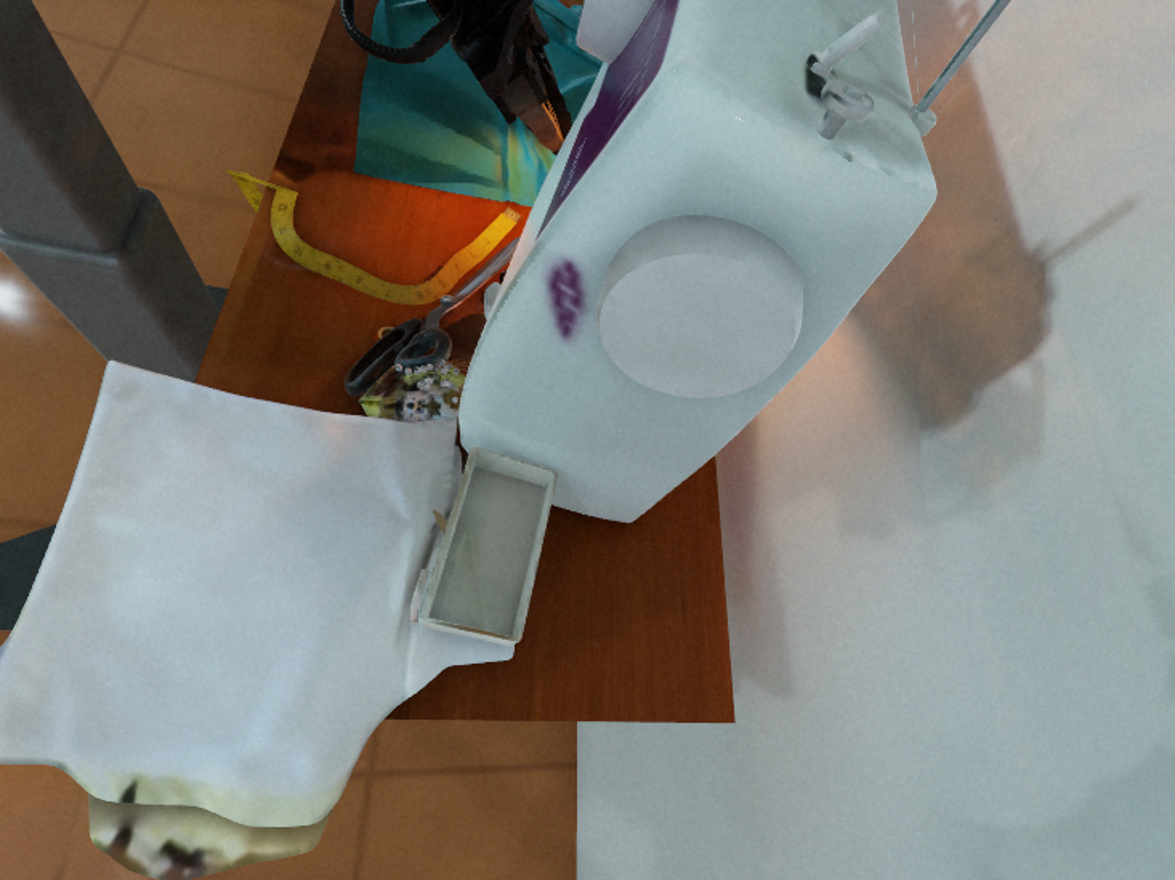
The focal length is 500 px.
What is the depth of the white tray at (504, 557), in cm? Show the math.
Physical size ≈ 11.9 cm
Edges: (463, 635), (503, 455)
Apparent size = sqrt((503 - 463)^2 + (635 - 455)^2) = 184 px
Distance = focal length * physical size / apparent size = 500 * 11.9 / 184 = 32.3 cm
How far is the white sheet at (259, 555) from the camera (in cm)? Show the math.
Physical size ≈ 23.2 cm
Edges: (214, 812), (286, 404)
Apparent size = sqrt((286 - 214)^2 + (812 - 404)^2) = 414 px
Distance = focal length * physical size / apparent size = 500 * 23.2 / 414 = 28.0 cm
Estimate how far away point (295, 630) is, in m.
0.278
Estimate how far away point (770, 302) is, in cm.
16.9
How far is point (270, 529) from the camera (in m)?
0.291
